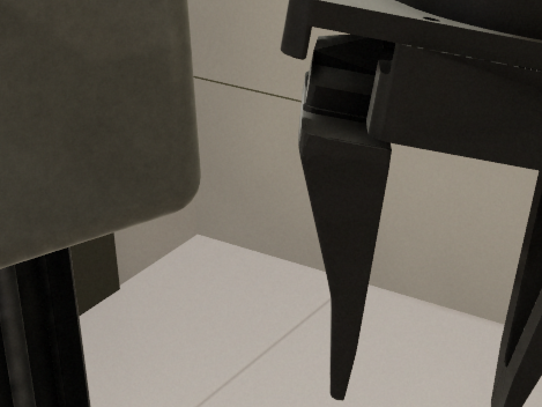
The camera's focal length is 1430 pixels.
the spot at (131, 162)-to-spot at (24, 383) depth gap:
155 millimetres
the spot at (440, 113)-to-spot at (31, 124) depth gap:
423 millimetres
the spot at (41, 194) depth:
751 millimetres
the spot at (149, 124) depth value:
773 millimetres
